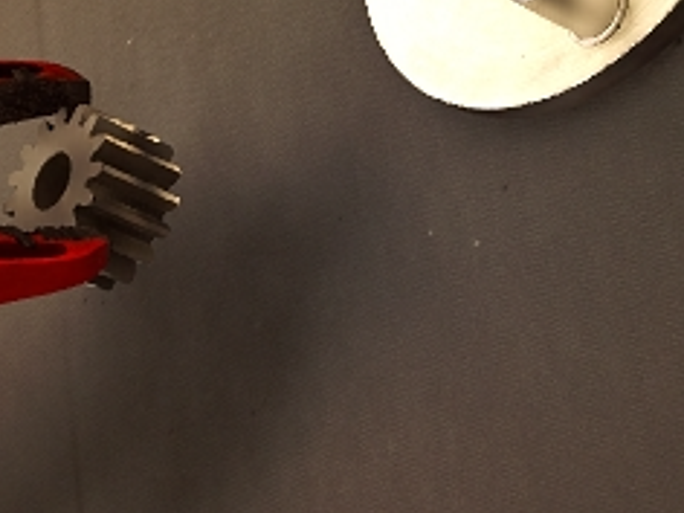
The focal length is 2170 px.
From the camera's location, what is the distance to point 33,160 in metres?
0.556

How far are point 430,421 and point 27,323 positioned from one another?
0.189m

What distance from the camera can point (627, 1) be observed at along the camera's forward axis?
0.496 metres

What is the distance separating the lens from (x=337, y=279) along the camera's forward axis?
0.558 metres

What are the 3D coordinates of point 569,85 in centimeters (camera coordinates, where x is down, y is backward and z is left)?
(-4.0, -50.3, -5.3)

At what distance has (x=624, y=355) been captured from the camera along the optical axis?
0.477 m

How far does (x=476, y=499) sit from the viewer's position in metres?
0.498

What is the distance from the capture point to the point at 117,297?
2.072 feet

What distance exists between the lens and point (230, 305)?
0.589m

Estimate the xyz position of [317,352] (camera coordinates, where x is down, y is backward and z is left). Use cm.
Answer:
(2.4, -55.6, 0.6)

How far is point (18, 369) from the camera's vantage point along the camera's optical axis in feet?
2.165

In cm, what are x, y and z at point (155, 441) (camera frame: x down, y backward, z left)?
(5.1, -59.7, 5.1)

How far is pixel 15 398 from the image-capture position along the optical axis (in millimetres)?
656
